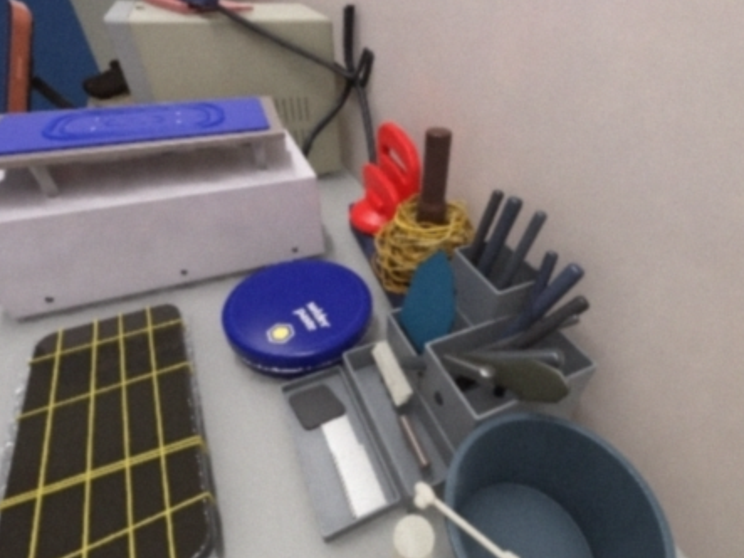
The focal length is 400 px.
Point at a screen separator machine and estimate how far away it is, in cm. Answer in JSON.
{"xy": [64, 217], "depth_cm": 23.5}
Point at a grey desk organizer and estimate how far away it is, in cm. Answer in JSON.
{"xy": [474, 336], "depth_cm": 20.2}
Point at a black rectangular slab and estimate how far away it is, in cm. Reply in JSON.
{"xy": [143, 483], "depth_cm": 17.1}
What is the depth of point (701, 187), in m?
0.137
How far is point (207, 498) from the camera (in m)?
0.168
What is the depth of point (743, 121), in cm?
12.2
